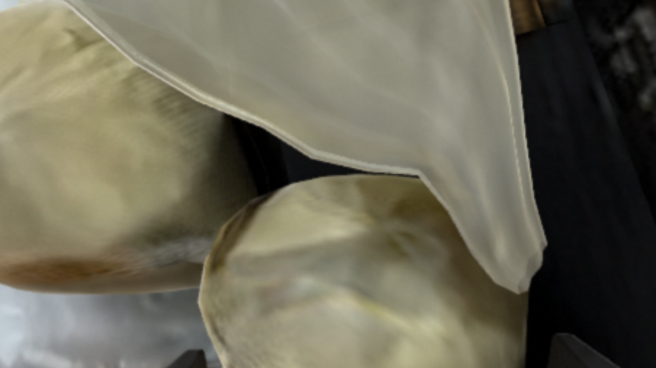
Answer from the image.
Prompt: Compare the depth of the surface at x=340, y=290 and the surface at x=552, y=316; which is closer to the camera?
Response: surface at x=340, y=290

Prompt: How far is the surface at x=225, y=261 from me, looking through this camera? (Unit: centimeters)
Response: 11.2

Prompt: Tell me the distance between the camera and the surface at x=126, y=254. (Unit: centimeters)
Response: 12.5

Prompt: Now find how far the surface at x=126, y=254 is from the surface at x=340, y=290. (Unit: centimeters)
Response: 5.3

